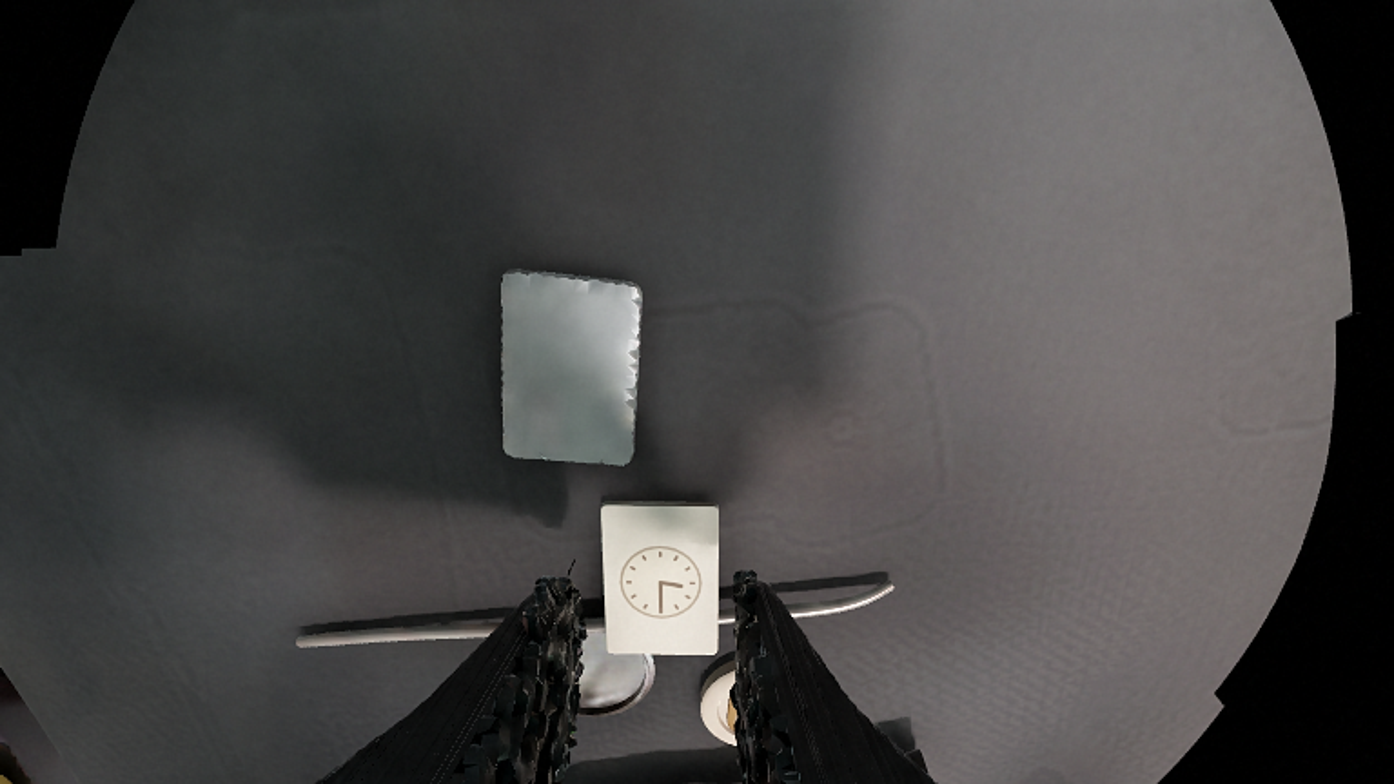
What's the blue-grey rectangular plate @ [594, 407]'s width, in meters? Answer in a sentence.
A grasp on the blue-grey rectangular plate @ [594, 407] requires a jaw opening of about 0.020 m.
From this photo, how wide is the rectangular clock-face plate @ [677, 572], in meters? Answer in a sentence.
A grasp on the rectangular clock-face plate @ [677, 572] requires a jaw opening of about 0.019 m.
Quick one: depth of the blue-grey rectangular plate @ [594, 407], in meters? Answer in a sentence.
The z-distance from the camera to the blue-grey rectangular plate @ [594, 407] is 0.113 m.
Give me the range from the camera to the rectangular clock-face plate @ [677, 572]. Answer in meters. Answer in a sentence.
The camera's distance to the rectangular clock-face plate @ [677, 572] comes out to 0.124 m.
